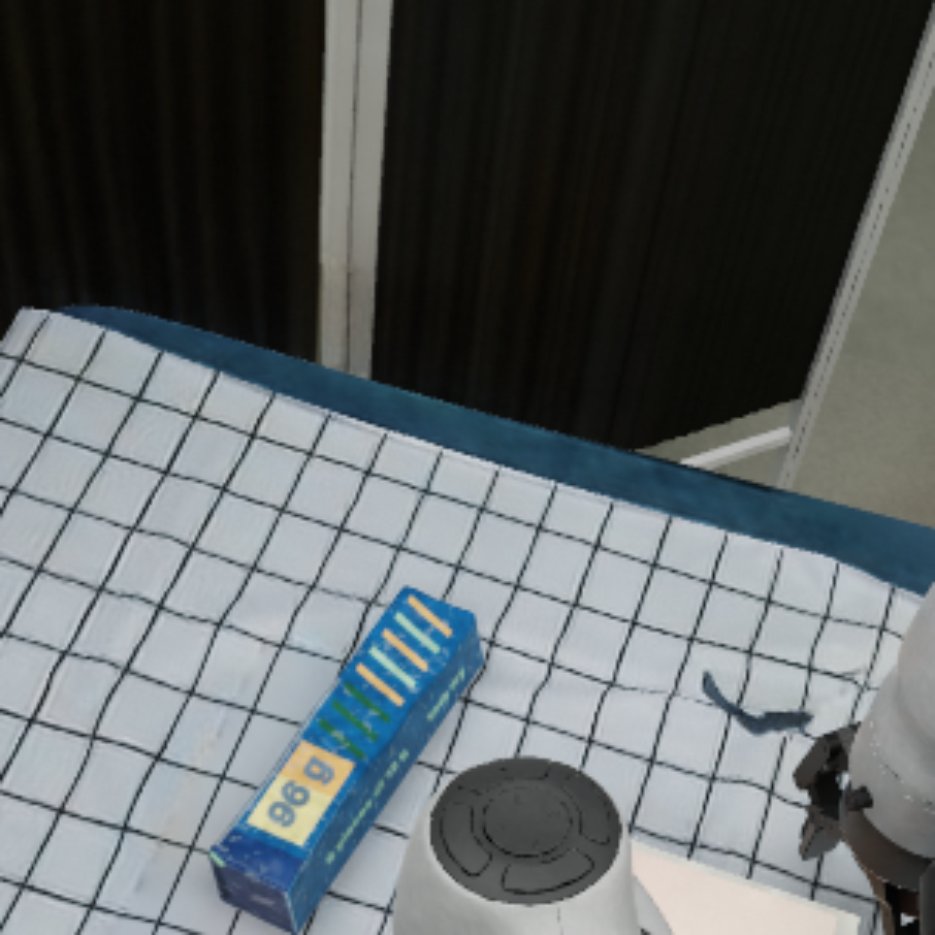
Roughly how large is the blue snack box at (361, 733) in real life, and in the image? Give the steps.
True size ~ 21.3 cm
Edge pixels: (241, 909), (451, 603)
Size in pixels = sqrt((451 - 241)**2 + (909 - 603)**2) = 371 px
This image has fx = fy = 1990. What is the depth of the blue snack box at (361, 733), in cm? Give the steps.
Distance = focal length * true size / size in pixels = 1990 * 21.3 / 371 = 114.3 cm
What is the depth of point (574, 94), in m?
1.516
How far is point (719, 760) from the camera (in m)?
1.188
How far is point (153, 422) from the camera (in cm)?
125.1
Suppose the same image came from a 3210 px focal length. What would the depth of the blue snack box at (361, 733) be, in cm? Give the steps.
Distance = focal length * true size / size in pixels = 3210 * 21.3 / 371 = 184.3 cm
